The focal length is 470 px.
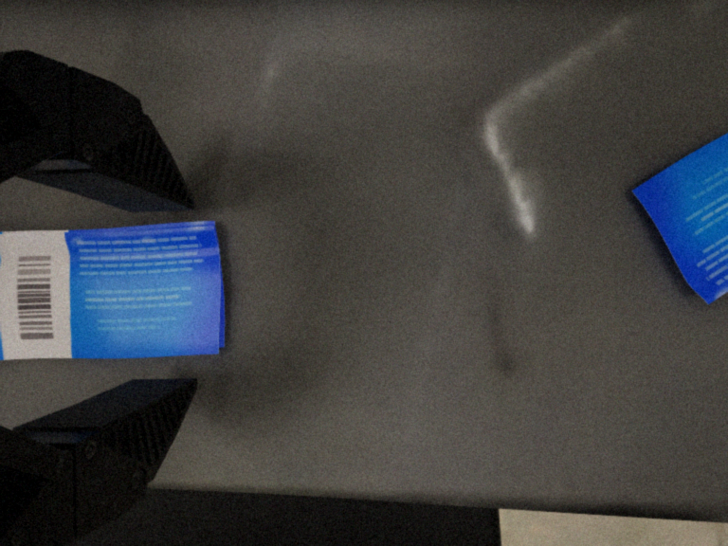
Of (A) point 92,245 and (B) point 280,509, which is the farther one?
(B) point 280,509

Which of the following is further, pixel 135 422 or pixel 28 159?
pixel 135 422

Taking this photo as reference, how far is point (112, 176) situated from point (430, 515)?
0.588 metres

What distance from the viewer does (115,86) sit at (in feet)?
0.453

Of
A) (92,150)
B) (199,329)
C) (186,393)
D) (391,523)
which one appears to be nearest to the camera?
(92,150)

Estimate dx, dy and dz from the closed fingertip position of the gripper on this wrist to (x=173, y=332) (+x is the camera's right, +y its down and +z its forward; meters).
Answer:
(-0.002, 0.017, 0.006)

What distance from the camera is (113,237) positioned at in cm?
20.5

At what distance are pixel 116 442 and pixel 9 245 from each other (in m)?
0.129

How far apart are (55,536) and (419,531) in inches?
22.44

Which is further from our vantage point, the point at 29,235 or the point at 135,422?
the point at 29,235

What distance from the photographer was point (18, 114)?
4.18 inches

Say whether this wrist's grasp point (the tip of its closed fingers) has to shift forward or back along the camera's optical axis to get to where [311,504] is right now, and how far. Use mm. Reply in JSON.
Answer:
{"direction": "forward", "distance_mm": 398}

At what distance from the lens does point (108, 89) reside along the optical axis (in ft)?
0.442

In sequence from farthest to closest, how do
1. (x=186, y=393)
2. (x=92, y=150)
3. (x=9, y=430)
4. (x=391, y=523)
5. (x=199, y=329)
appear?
(x=391, y=523)
(x=199, y=329)
(x=186, y=393)
(x=92, y=150)
(x=9, y=430)

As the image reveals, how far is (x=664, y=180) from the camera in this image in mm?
200

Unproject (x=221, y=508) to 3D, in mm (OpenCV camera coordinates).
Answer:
(-184, 304, 601)

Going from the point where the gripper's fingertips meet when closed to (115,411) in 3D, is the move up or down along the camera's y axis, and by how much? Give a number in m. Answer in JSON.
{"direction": "down", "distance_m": 0.033}

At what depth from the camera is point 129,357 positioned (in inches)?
8.16

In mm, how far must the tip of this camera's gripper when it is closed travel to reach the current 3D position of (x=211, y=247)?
26

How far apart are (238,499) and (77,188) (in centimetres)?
55.8

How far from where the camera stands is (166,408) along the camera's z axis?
0.539 ft

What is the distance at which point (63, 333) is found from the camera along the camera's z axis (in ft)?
0.681

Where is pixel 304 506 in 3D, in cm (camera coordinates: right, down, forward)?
(-7.6, 30.0, 59.8)

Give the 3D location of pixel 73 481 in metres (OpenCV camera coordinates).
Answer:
(-0.073, 0.052, 0.117)

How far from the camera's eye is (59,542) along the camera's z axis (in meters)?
0.110

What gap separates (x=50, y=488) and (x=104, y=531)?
0.633 m
